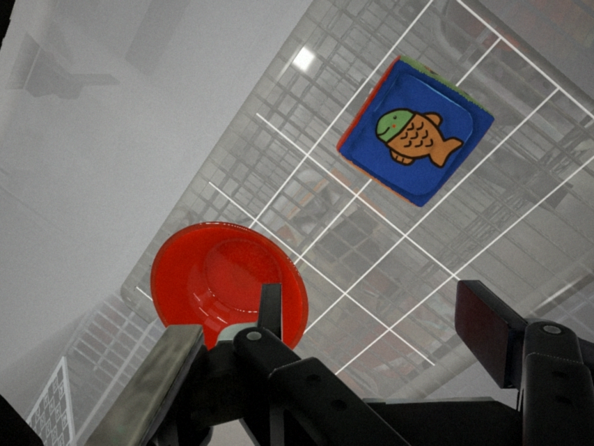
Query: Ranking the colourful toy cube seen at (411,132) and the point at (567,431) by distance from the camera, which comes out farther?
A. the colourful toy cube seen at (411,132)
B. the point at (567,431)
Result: A
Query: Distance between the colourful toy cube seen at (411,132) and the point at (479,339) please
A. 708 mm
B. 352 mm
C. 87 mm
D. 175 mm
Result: D
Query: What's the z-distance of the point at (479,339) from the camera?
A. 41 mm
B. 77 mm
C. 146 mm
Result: C
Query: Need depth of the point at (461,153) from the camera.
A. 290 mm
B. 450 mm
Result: A
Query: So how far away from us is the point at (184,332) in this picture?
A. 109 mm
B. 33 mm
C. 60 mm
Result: A
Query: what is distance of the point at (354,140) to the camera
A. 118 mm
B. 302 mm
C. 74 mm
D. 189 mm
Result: B
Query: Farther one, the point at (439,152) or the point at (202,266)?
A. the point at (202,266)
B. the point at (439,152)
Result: A
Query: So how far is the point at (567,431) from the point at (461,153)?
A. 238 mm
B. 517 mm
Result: A
